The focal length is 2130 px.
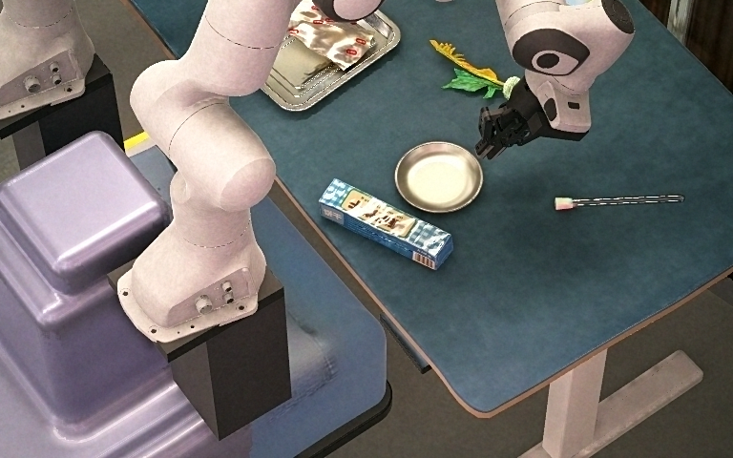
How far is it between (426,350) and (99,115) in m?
0.734

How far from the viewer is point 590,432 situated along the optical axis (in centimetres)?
379.0

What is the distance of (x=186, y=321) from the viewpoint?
3.129 metres

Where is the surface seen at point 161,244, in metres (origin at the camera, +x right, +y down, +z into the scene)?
(-0.297, 0.023, 3.101)

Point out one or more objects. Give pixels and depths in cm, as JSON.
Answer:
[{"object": "blue biscuit box", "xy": [432, 246], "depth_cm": 317.9}, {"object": "silver metal plate", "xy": [429, 180], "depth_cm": 330.2}, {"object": "clear tube", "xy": [580, 200], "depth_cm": 325.9}]

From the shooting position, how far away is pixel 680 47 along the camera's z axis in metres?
3.452

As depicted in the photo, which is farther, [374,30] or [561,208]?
[374,30]

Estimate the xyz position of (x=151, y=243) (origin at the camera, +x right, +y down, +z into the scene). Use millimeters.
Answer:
(-316, 22, 3132)

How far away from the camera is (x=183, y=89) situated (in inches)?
112.01

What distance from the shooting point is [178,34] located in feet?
11.401

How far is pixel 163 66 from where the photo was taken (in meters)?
2.913

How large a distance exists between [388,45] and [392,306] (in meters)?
0.486

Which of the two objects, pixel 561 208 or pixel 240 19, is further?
pixel 561 208

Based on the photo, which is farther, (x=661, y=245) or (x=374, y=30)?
(x=374, y=30)

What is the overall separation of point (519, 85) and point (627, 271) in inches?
12.98

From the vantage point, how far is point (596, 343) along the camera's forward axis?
3.134m

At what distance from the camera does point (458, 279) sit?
125.96 inches

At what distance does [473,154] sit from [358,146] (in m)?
0.181
